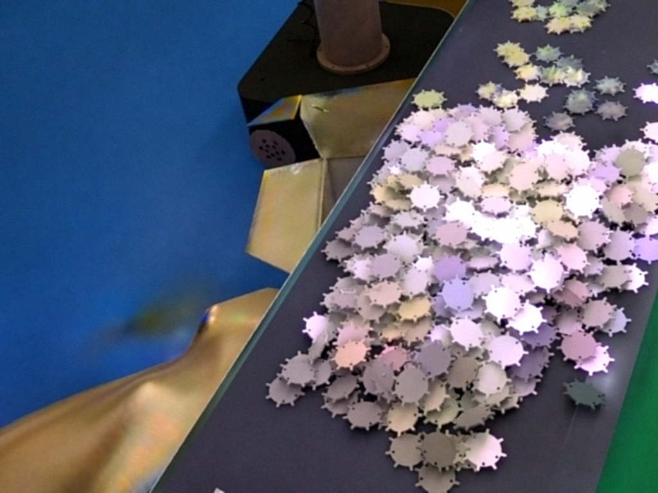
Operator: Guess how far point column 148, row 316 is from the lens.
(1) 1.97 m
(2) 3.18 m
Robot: 1
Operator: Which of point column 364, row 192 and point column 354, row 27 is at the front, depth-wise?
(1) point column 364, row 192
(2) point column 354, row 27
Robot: 1
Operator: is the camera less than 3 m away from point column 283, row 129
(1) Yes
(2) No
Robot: 1
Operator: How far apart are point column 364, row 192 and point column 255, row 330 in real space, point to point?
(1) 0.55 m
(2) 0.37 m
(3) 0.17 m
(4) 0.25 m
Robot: 4
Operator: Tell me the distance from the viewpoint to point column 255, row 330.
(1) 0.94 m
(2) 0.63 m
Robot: 1
